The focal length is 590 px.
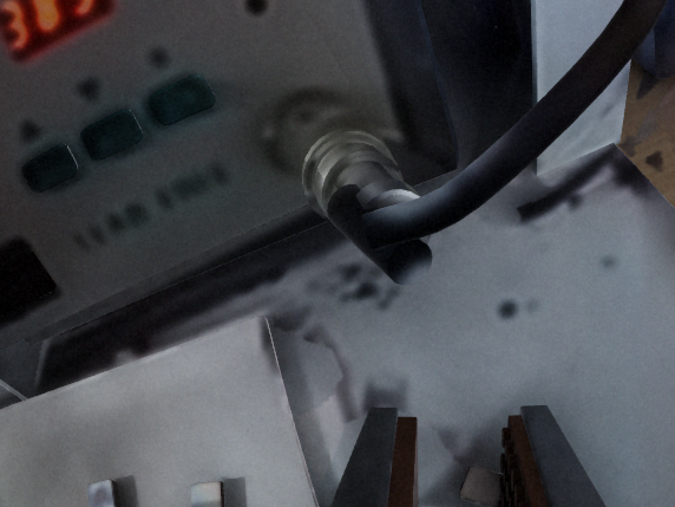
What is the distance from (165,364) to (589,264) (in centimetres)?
9.5

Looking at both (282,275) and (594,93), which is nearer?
(594,93)

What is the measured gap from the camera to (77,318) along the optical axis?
0.431ft

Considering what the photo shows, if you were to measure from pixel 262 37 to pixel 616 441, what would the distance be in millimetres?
100

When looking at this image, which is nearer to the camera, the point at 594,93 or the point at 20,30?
the point at 594,93

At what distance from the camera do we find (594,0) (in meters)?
0.10

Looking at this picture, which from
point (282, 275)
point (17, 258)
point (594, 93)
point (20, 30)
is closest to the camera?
point (594, 93)

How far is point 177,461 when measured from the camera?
0.371 feet

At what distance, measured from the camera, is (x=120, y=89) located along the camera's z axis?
10.5 cm

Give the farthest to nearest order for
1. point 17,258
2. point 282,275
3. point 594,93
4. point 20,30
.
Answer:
point 282,275
point 17,258
point 20,30
point 594,93

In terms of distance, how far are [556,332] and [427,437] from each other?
1.30 inches

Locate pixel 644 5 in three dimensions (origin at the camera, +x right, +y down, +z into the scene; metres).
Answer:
(0.034, -0.028, 0.057)

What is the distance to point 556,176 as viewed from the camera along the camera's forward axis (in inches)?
5.25

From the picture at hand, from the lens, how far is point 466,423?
0.11m

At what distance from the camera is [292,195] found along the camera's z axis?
124 millimetres

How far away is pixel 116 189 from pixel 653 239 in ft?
0.38

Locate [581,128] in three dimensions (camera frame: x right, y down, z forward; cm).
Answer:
(5.6, -2.9, 12.7)

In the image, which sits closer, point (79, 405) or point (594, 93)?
point (594, 93)

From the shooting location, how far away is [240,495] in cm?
10.6

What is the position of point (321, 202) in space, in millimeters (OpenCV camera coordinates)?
(-3, -9, 102)

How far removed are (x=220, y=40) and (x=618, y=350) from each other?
9.7 cm

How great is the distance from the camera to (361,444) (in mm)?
80
